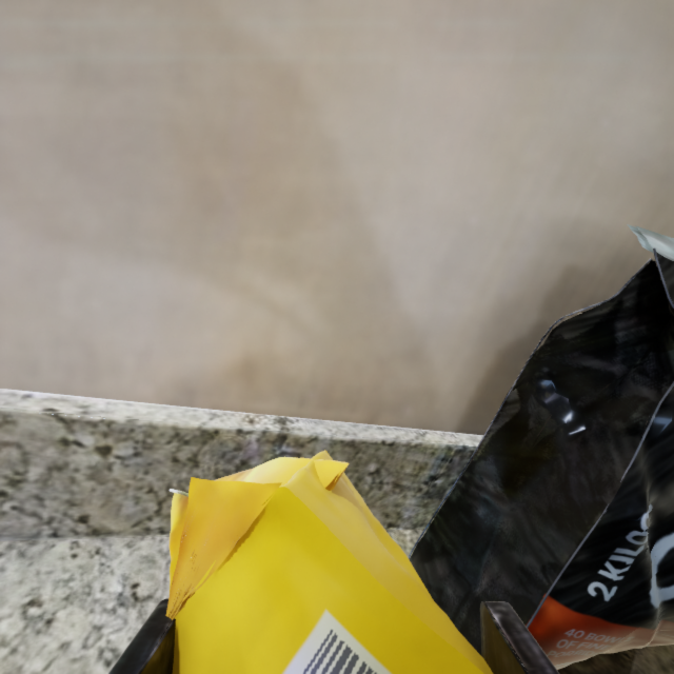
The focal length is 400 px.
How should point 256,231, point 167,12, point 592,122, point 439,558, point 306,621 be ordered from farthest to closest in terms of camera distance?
point 439,558 → point 592,122 → point 256,231 → point 167,12 → point 306,621

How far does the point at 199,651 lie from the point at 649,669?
0.45m

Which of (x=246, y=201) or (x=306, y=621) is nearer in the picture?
(x=306, y=621)

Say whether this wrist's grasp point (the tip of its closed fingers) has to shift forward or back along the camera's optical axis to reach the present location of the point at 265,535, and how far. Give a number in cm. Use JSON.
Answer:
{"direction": "back", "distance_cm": 1.9}

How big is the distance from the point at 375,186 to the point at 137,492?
256 millimetres

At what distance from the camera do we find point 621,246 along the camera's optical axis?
332mm

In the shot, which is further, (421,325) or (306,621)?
(421,325)

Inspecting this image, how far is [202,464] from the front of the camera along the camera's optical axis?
279 mm

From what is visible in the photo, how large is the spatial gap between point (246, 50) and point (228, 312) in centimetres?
14.0

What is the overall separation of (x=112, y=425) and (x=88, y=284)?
0.09m

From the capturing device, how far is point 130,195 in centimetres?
20.9

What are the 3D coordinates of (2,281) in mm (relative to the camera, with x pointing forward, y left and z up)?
(209, 175, 29)

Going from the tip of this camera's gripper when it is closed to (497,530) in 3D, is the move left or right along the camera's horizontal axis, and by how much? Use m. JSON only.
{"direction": "right", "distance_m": 0.111}

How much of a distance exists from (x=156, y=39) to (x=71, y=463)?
240 mm

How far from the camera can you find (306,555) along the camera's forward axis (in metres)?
0.08

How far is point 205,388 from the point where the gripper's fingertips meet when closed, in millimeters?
194

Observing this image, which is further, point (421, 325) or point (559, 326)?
point (421, 325)

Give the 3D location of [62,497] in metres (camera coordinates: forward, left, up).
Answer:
(0.257, 0.177, -0.103)

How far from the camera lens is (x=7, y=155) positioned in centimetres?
18.7

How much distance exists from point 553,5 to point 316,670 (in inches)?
12.74

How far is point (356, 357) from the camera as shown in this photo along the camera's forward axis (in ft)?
0.99

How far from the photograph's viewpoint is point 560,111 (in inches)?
10.26

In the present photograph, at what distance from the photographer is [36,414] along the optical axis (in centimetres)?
22.7

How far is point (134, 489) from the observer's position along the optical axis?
0.27m

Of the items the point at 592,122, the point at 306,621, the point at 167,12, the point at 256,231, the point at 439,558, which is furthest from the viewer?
the point at 439,558

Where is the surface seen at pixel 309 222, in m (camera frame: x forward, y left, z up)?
(0.244, 0.017, 0.070)

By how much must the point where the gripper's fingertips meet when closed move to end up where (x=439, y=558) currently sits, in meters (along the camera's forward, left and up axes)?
(0.195, -0.078, -0.093)
